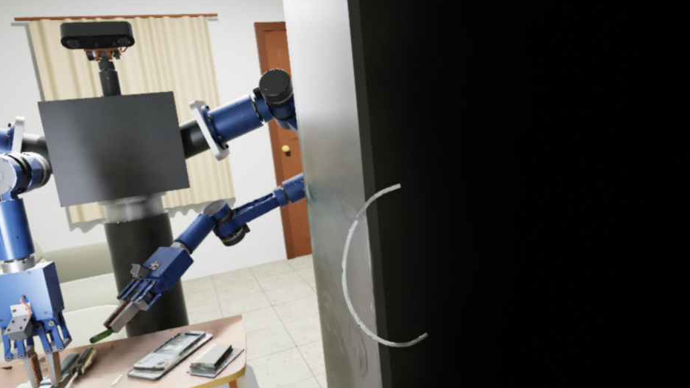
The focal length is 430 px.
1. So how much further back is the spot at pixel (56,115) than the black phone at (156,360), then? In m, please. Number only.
0.239
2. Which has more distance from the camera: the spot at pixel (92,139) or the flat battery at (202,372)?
spot at pixel (92,139)
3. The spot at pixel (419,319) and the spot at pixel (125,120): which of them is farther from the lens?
spot at pixel (125,120)
